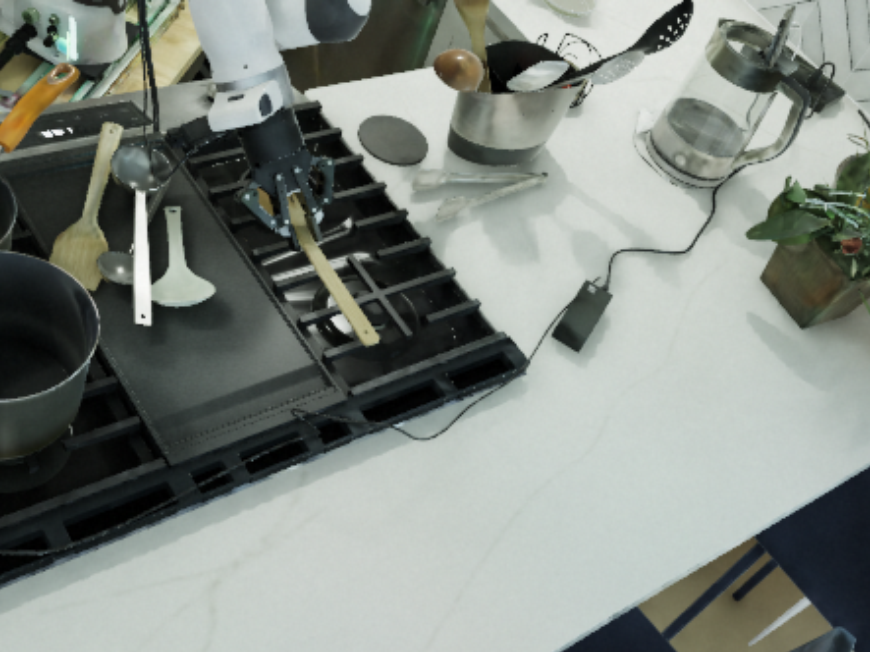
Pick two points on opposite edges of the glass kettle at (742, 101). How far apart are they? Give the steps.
True size ≈ 28.8 cm
Opposite edges: (696, 176), (793, 20)
Size in the image = sqrt((793 - 696)^2 + (176 - 20)^2) = 184 px
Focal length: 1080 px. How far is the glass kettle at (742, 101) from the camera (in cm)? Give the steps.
Distance = focal length * true size / size in the image = 1080 * 28.8 / 184 = 169.0 cm
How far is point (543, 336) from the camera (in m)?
1.474
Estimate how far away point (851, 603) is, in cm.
170.4
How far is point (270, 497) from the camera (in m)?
1.216
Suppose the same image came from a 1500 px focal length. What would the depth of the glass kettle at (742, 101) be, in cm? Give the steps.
Distance = focal length * true size / size in the image = 1500 * 28.8 / 184 = 234.8 cm
